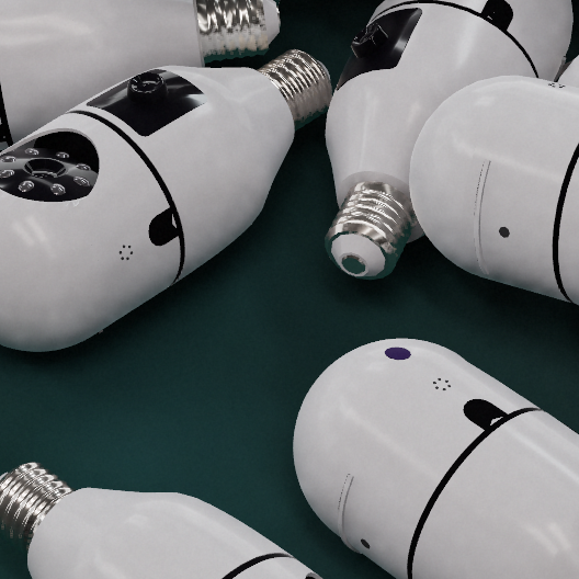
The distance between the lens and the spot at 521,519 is 36.3 inches.
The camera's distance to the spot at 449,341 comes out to 41.6 inches.
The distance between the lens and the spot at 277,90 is 42.4 inches.
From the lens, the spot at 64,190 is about 39.9 inches away.
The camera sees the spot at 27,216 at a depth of 39.7 inches.
